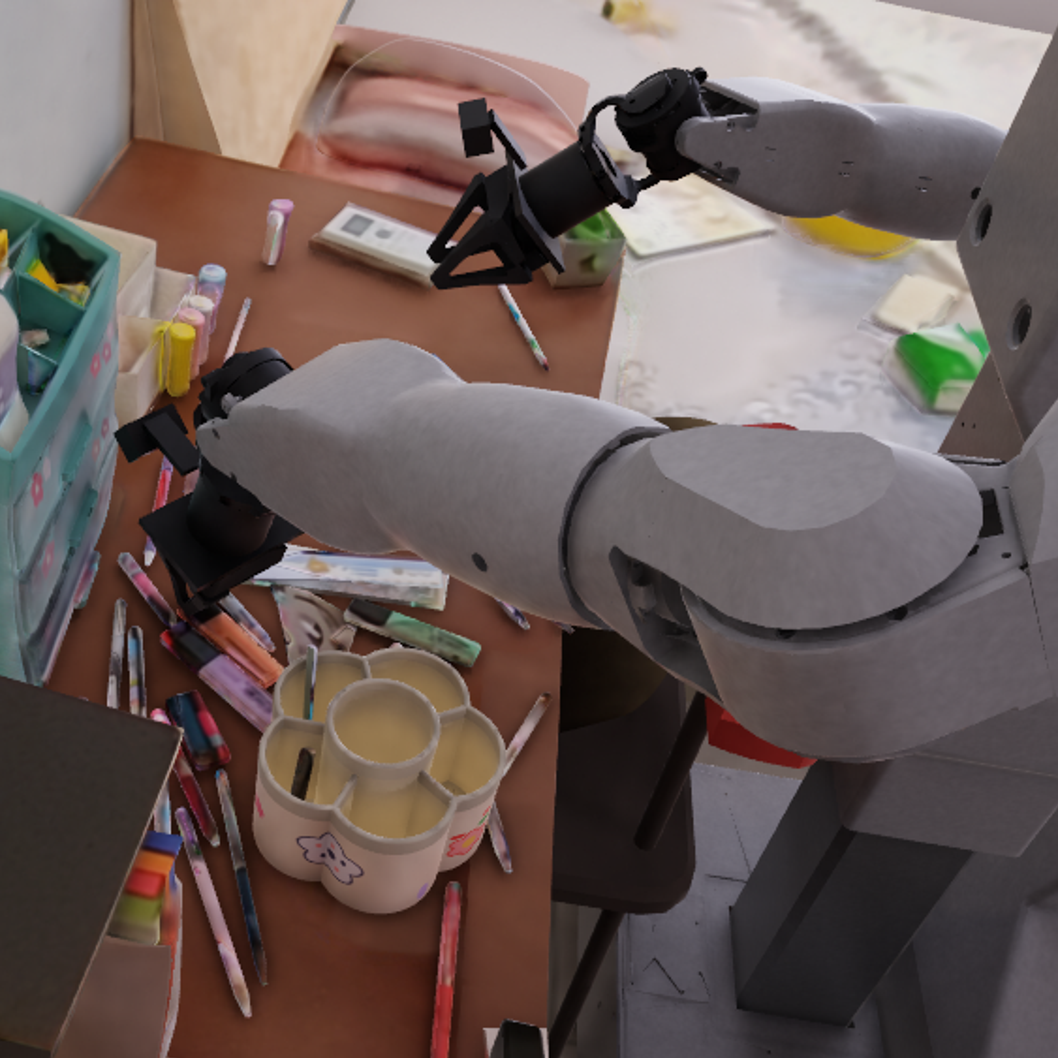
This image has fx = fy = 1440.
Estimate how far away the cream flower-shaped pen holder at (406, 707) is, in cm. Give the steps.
Actual span ≈ 17.4 cm
Opposite edges: (342, 903), (410, 648)
Apparent span = sqrt((410 - 342)^2 + (903 - 648)^2) = 264 px
Depth = focal length * actual span / apparent span = 1440 * 17.4 / 264 = 94.9 cm
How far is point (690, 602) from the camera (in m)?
0.55
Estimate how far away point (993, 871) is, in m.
1.37
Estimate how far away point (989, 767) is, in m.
1.14
